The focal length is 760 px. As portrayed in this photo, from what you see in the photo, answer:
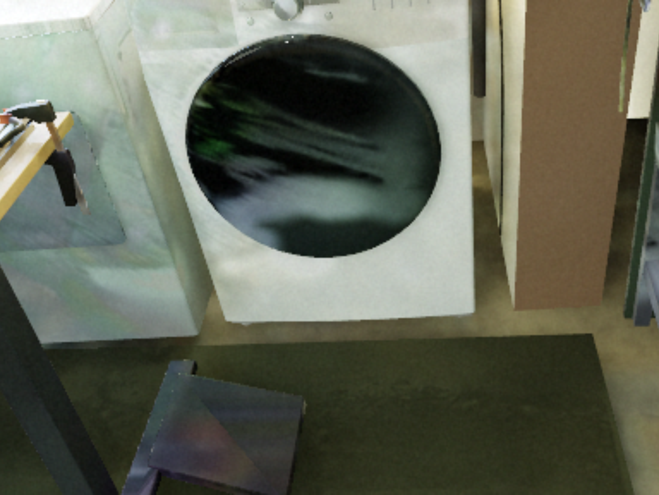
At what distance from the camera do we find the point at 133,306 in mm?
2074

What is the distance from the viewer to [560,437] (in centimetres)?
170.6

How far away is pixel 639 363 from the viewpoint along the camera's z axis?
1.842 meters

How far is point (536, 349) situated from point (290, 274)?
0.655 metres

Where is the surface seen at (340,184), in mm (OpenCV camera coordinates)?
(25, -139, 1685)

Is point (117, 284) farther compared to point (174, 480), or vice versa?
point (117, 284)

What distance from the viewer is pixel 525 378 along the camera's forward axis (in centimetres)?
185.0

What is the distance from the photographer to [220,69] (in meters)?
1.541

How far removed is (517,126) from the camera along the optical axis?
5.730 ft

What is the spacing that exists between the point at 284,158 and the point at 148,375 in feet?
2.530

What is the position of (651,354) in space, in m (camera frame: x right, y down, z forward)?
(0.799, 0.266, 1.857)

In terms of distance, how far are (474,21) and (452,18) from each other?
0.959 m

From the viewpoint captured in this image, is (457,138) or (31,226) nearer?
(457,138)

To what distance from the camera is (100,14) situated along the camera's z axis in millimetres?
1627

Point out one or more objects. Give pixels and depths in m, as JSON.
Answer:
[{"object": "washing machine door", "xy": [287, 148], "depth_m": 1.636}]

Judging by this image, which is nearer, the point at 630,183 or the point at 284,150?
the point at 284,150

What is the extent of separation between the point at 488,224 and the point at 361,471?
3.149 feet

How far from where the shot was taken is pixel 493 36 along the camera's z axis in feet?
7.120
